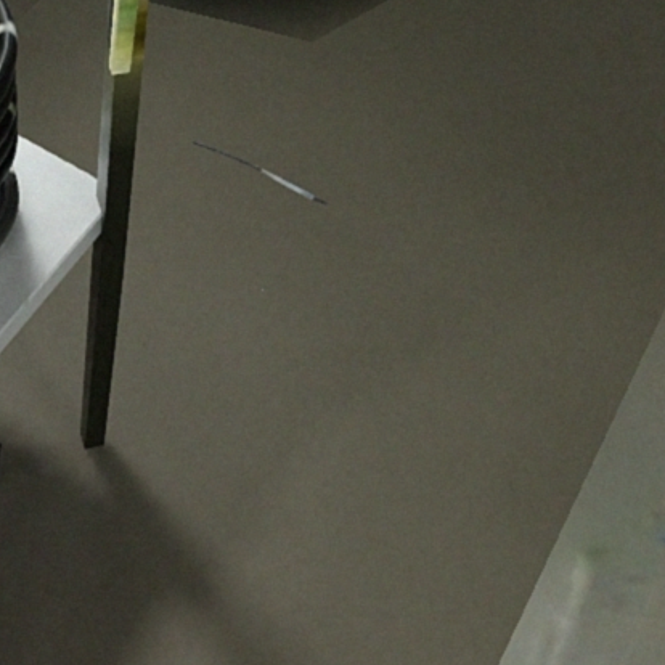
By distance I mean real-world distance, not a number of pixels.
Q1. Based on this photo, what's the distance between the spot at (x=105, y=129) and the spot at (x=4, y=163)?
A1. 0.5 feet.

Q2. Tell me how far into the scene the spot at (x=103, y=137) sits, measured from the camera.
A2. 6.1 feet.

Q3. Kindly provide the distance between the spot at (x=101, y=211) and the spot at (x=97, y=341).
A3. 1.1 feet.

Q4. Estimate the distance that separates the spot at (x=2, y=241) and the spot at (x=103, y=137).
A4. 0.7 feet.

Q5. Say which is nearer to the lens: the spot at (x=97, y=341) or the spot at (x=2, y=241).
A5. The spot at (x=2, y=241).

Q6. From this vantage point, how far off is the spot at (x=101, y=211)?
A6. 6.5 feet.

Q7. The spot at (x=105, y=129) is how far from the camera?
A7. 6.1 feet.

